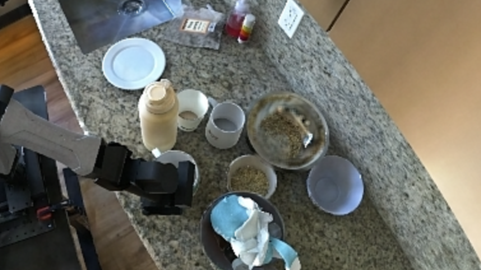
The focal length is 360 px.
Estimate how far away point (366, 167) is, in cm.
98.5
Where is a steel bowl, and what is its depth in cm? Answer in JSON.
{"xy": [268, 156], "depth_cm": 99.9}
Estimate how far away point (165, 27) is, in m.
1.055
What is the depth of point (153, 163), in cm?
61.7
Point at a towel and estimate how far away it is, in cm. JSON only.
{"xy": [232, 223], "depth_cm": 74.3}
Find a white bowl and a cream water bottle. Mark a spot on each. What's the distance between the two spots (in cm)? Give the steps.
White bowl: pixel (324, 182), depth ≈ 101.9 cm
Cream water bottle: pixel (158, 134), depth ≈ 80.6 cm
Difference in the image plane ≈ 43.5 cm
Depth difference = 101.9 − 80.6 = 21.3 cm
Straight-line distance = √(difference in the image plane² + depth difference²) = √(43.5² + 21.3²) = 48.4 cm
